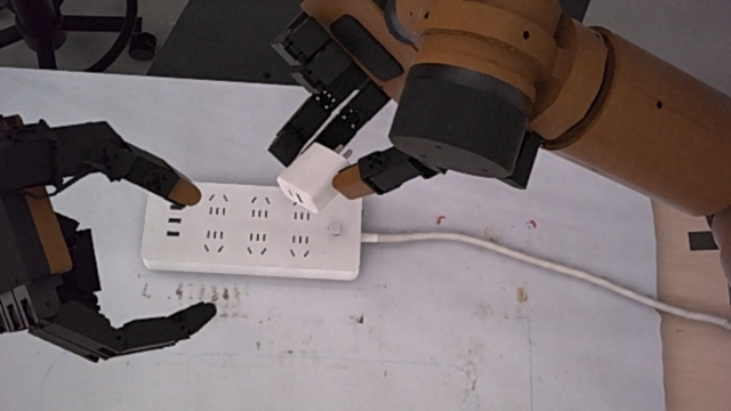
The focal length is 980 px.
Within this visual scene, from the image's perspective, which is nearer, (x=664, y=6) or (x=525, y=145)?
(x=525, y=145)

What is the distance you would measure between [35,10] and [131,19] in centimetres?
16.1

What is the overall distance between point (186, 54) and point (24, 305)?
2.386 ft

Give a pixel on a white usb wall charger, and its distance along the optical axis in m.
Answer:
[308,192], 0.821 m

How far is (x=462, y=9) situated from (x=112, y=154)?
0.896 feet

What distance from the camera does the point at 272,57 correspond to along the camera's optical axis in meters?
1.372

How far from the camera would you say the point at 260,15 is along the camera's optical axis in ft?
4.583

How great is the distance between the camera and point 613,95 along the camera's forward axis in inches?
23.04

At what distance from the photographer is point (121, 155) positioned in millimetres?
684

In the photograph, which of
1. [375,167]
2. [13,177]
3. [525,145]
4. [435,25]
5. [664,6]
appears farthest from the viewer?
[664,6]

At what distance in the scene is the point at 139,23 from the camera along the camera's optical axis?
170.5 centimetres

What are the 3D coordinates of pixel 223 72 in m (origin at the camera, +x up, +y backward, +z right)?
(0.185, -1.358, -0.198)

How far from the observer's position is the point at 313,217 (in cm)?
97.0

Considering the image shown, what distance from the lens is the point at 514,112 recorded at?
0.558 meters

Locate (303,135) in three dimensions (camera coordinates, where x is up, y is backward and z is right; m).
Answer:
(0.063, -0.880, -0.056)

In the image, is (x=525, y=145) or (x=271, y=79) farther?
(x=271, y=79)

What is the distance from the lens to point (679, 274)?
102.3 cm

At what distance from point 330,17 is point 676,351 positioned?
0.493 meters
